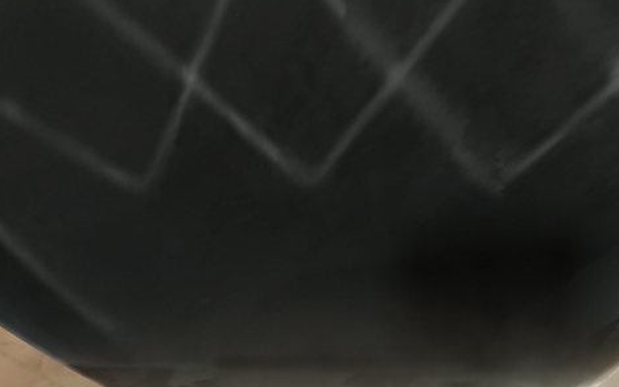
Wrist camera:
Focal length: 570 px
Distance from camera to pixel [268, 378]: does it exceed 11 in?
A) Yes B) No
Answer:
A
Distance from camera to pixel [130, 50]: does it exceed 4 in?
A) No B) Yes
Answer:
B
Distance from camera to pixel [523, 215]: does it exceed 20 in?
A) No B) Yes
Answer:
A
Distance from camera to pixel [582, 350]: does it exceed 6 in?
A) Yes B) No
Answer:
A
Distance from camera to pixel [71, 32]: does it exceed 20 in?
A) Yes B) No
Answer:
B
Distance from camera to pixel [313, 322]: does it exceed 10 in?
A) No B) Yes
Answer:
B
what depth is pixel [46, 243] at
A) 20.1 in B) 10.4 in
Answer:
B
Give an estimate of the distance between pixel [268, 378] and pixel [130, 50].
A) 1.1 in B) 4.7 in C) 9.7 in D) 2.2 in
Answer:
C
